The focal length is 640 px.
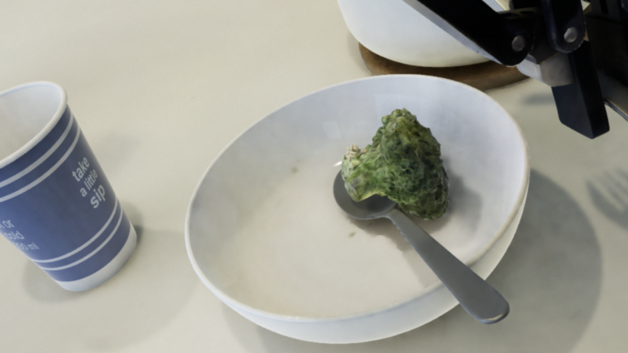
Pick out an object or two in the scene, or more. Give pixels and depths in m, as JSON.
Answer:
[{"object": "silver utensil", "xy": [457, 280], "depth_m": 0.255}, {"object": "green broccoli", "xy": [407, 181], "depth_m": 0.324}, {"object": "blue cup", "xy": [17, 142], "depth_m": 0.413}]

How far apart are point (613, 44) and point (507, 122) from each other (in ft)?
0.340

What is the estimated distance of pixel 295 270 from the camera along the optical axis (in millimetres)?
358

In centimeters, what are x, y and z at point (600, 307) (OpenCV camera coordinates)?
(13.2, 6.0, 29.7)

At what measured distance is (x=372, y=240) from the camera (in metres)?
0.358

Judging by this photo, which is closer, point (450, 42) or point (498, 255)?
point (498, 255)

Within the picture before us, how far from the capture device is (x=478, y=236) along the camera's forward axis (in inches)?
13.01

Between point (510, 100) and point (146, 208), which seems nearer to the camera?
point (510, 100)

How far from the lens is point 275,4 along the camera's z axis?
25.42 inches

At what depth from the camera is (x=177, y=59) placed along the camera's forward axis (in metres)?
0.622

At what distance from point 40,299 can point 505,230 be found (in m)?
0.304

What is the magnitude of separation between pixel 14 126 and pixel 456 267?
0.297 meters

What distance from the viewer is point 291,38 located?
1.915 ft

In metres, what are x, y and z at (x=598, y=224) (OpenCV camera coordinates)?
(0.146, 0.024, 0.332)

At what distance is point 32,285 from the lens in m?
0.433

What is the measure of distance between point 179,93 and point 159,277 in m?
0.218

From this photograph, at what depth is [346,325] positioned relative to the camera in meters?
0.270
